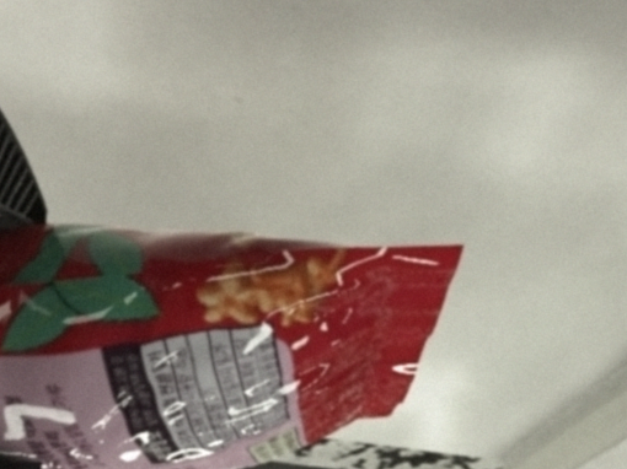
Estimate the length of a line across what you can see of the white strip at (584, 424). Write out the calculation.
True size: about 5.0 cm
Edges: (571, 406), (606, 453)
Size in the image = sqrt((606 - 571)^2 + (453 - 406)^2) = 59 px
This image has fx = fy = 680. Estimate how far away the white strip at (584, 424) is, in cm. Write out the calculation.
Distance from the camera = focal length * true size / size in the image = 680 * 5.0 / 59 = 57.6 cm
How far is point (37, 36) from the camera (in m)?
0.29
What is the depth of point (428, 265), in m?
0.13
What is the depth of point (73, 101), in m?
0.32
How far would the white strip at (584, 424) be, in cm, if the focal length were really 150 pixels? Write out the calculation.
Distance from the camera = focal length * true size / size in the image = 150 * 5.0 / 59 = 12.7 cm
